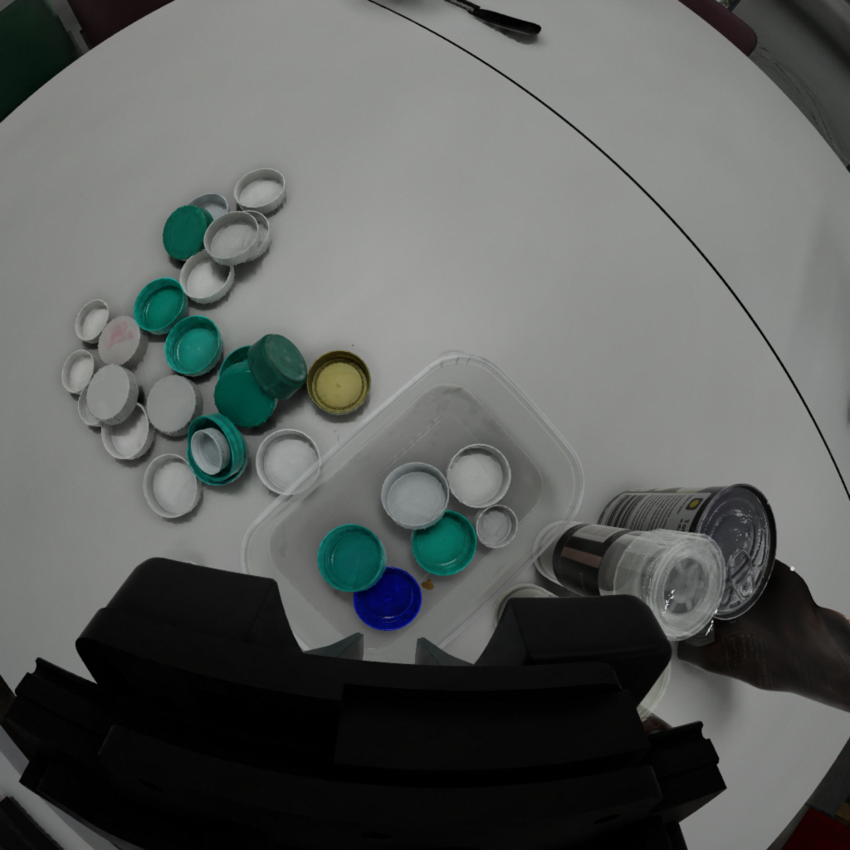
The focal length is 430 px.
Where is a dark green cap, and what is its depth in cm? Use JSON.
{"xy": [288, 365], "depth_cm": 24.2}
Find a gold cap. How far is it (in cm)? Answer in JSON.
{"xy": [342, 373], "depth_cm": 27.2}
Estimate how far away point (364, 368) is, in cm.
26.6
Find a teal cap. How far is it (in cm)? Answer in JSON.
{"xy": [339, 563], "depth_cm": 24.8}
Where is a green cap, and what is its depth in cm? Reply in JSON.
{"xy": [456, 552], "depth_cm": 26.3}
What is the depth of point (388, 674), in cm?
3.5
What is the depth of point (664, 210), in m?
0.337
